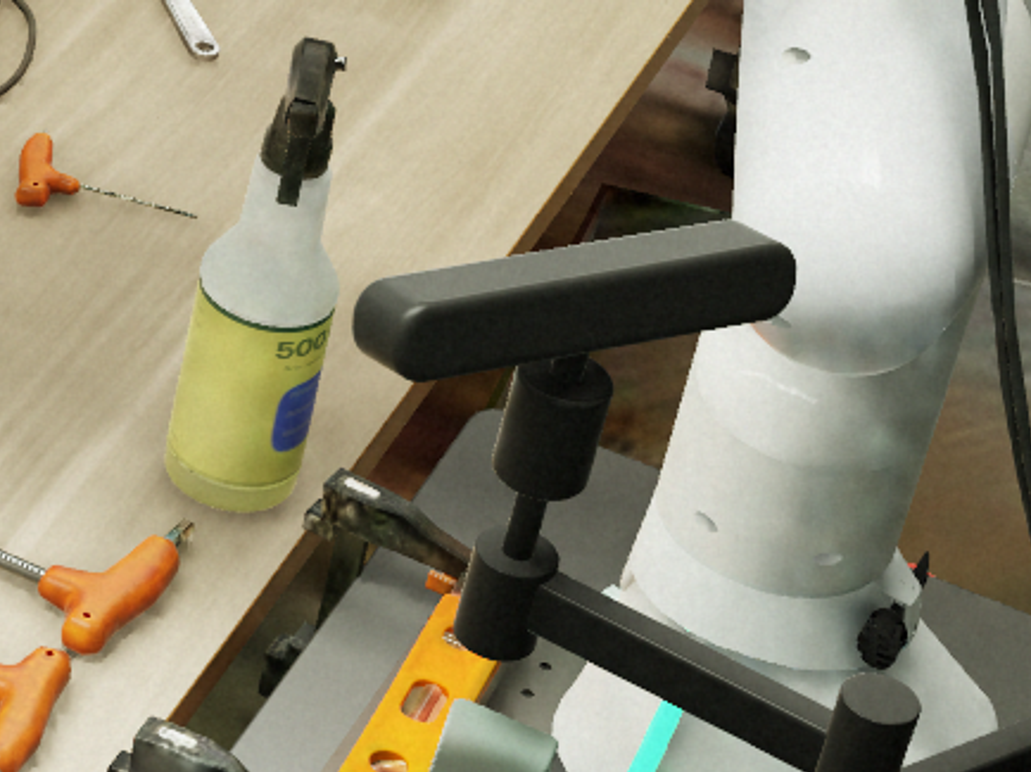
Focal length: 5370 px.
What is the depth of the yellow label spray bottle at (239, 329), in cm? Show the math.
Physical span ~ 6.8 cm
Edges: (190, 320), (325, 347)
Span in the image = sqrt((325 - 190)**2 + (347 - 320)**2) = 138 px
Distance from the camera = focal length * physical span / span in the image = 5370 * 6.8 / 138 = 264.6 cm
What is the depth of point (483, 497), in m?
2.696
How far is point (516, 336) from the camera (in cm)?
187.6
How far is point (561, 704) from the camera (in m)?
2.486
